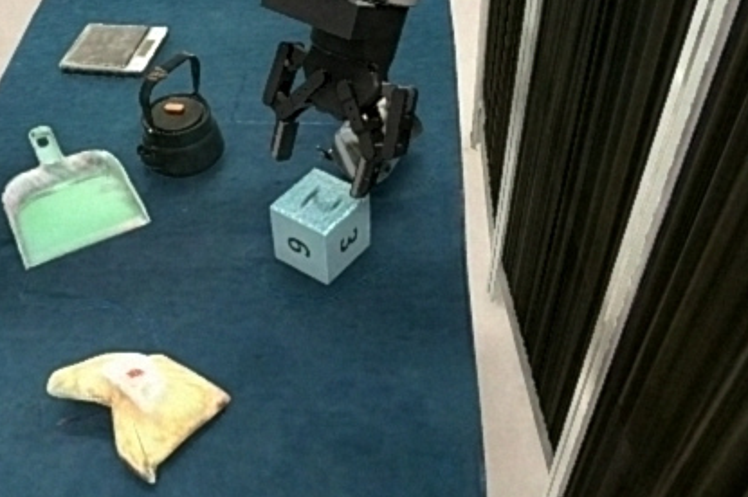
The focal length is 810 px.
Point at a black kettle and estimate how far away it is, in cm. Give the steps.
Location: (184, 161)
Edge pixels: (155, 68), (190, 176)
Size in the image = sqrt((190 - 155)^2 + (176 - 68)^2) = 114 px
Physical size ≈ 11.8 cm
Depth = focal length * physical size / size in the image = 810 * 11.8 / 114 = 83.8 cm
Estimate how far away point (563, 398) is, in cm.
126.5
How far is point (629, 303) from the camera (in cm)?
94.1
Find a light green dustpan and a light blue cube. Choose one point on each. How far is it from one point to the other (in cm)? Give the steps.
Light green dustpan: at (44, 222), depth ≈ 89.8 cm
Light blue cube: at (318, 211), depth ≈ 76.6 cm
Difference in the image plane ≈ 29.8 cm
Depth difference = 89.8 - 76.6 = 13.2 cm
Total distance = sqrt(difference in the image plane^2 + depth difference^2) = sqrt(29.8^2 + 13.2^2) = 32.6 cm
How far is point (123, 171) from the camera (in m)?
0.904
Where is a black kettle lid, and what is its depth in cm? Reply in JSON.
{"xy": [175, 112], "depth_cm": 88.8}
